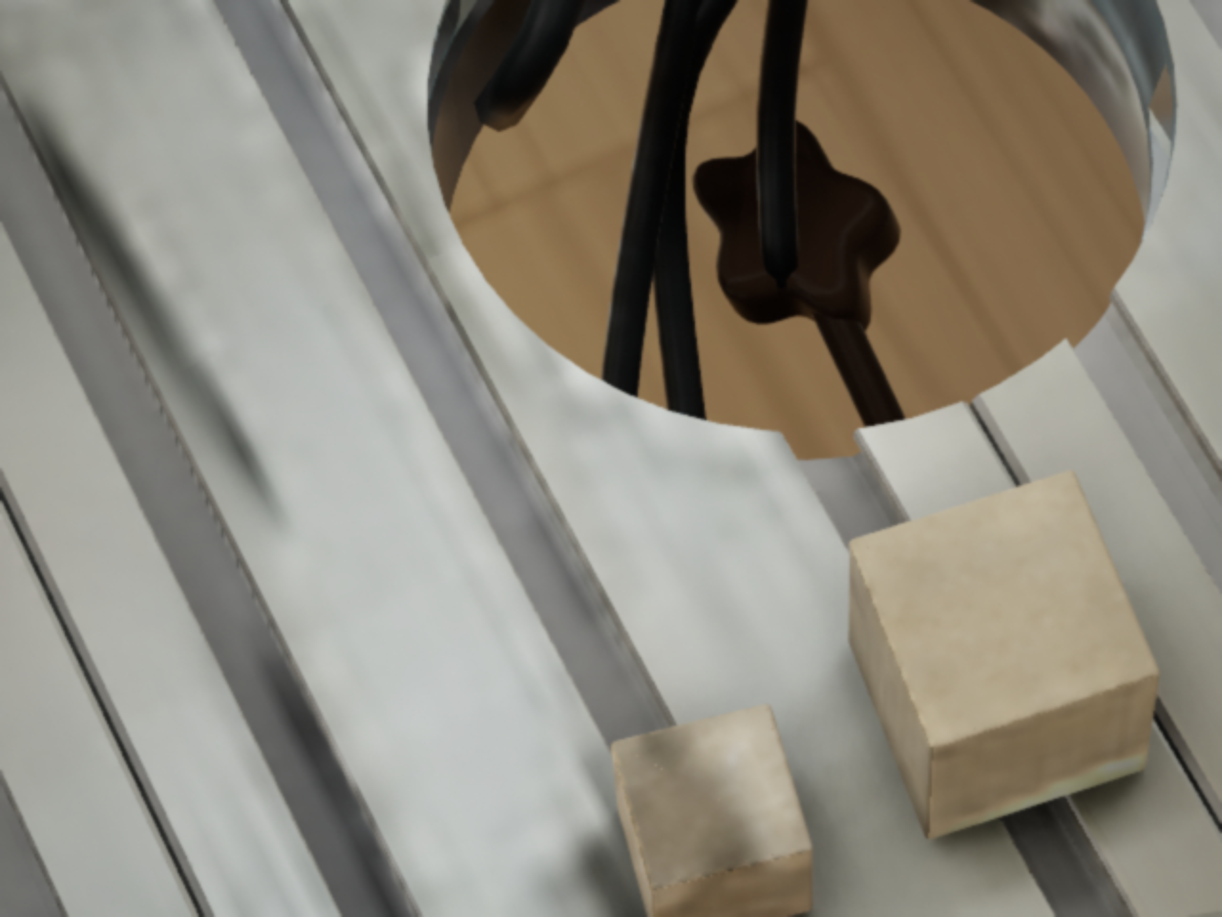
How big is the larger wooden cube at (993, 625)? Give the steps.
Physical size ≈ 4.1 cm
Edges: (954, 506), (1052, 800)
Size in pixels = sqrt((1052 - 954)^2 + (800 - 506)^2) = 310 px
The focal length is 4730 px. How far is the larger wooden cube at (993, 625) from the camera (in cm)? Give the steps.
Distance from the camera = focal length * physical size / size in pixels = 4730 * 4.1 / 310 = 62.6 cm
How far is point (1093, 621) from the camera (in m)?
0.576
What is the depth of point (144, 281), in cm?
63.7
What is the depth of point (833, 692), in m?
0.606
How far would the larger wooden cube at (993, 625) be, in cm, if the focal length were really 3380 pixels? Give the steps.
Distance from the camera = focal length * physical size / size in pixels = 3380 * 4.1 / 310 = 44.7 cm
